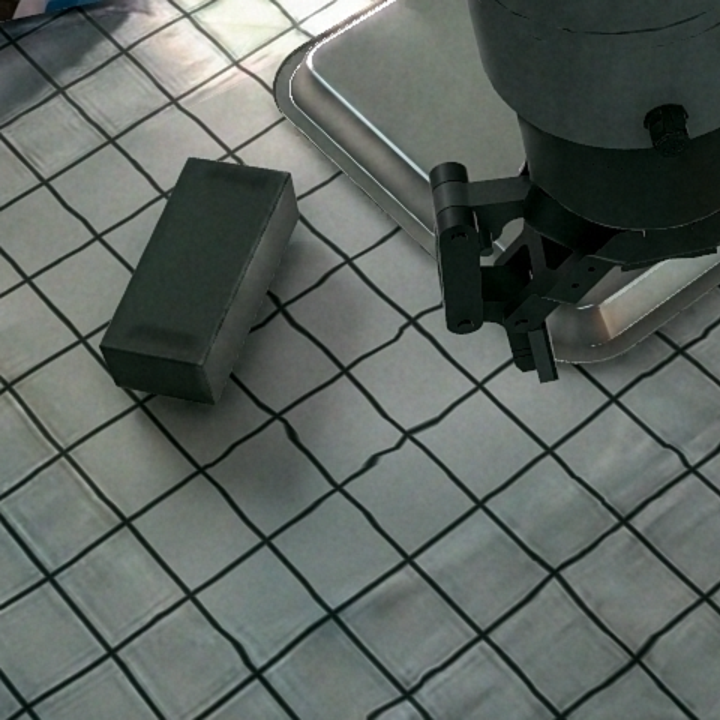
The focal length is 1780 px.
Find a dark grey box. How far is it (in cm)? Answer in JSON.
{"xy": [207, 233], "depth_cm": 78.9}
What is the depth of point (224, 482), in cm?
75.8
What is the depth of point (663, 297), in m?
0.797
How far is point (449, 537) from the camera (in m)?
0.737
